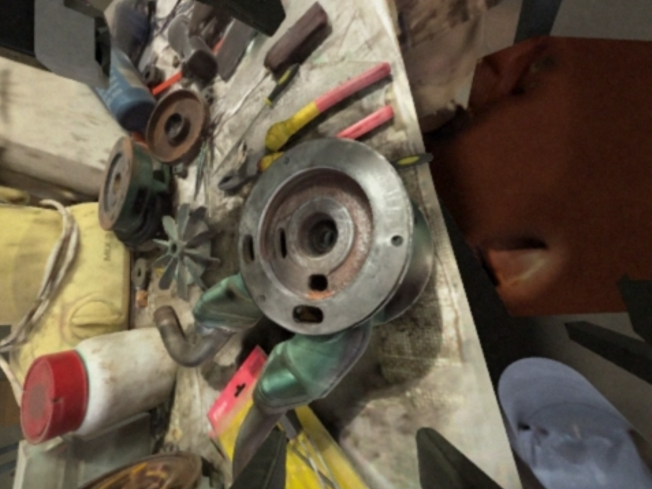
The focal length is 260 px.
The vector from the surface at x=440, y=68 to the orange-red stool at x=540, y=202 has a length of 49.1 cm.
The vector from the upturned bucket at x=582, y=454 to the fan impeller at x=194, y=247 has a length of 73.7 cm.
The vector from the green pump housing at x=334, y=280 to the white jar at x=125, y=379 has a length of 25.5 cm.
